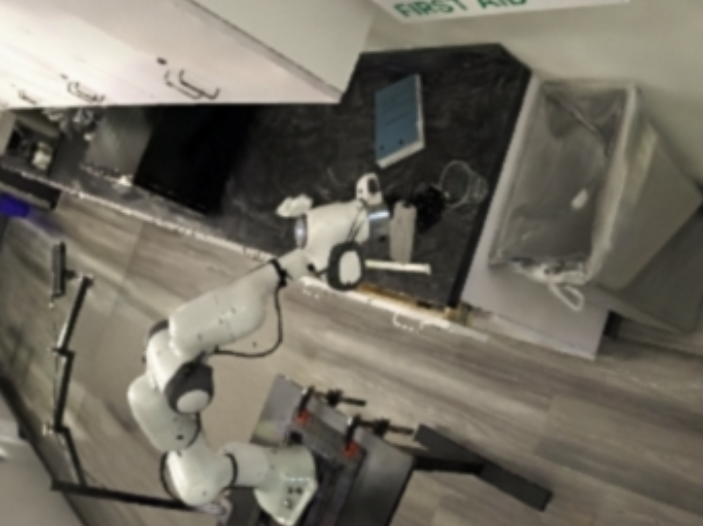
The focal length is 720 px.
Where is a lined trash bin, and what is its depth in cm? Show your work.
Position in the image: (555, 246)
Endpoints: (538, 282), (598, 82)
Apparent size = sqrt((598 - 538)**2 + (282 - 82)**2) = 209 px
Physical size ~ 50.0 cm
Distance = focal length * physical size / apparent size = 720 * 50.0 / 209 = 172.2 cm
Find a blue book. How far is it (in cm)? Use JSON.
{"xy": [398, 97], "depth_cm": 196.5}
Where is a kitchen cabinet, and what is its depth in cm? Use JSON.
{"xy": [238, 64], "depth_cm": 135.8}
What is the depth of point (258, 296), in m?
1.37
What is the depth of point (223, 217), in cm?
242.7
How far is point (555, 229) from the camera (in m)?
1.78
